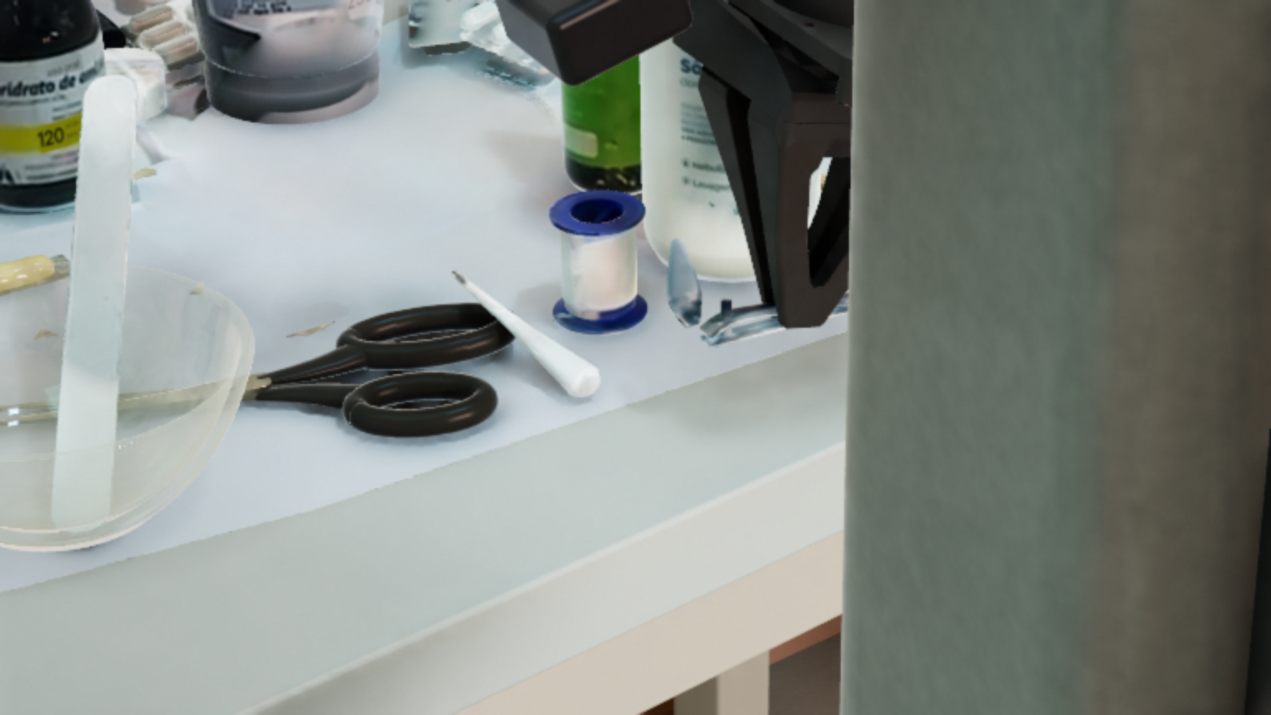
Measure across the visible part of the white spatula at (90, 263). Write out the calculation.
Real span ≈ 1.7 cm
Edges: (71, 262), (125, 266)
Apparent span = √((125 − 71)² + (266 − 262)²) = 54 px
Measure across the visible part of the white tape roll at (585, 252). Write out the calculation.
Real span ≈ 4.7 cm
Edges: (595, 190), (600, 335)
Apparent span = √((600 − 595)² + (335 − 190)²) = 145 px
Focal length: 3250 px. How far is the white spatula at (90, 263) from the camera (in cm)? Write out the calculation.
Depth = focal length × real span / apparent span = 3250 × 1.7 / 54 = 102.3 cm
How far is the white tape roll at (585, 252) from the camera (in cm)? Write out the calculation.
Depth = focal length × real span / apparent span = 3250 × 4.7 / 145 = 105.3 cm
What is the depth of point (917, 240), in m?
0.511
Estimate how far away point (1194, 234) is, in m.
0.462
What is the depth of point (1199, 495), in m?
0.483
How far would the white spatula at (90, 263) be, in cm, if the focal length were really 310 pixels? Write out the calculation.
Depth = focal length × real span / apparent span = 310 × 1.7 / 54 = 9.8 cm
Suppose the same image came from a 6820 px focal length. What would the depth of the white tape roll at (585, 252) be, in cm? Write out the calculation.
Depth = focal length × real span / apparent span = 6820 × 4.7 / 145 = 221.1 cm
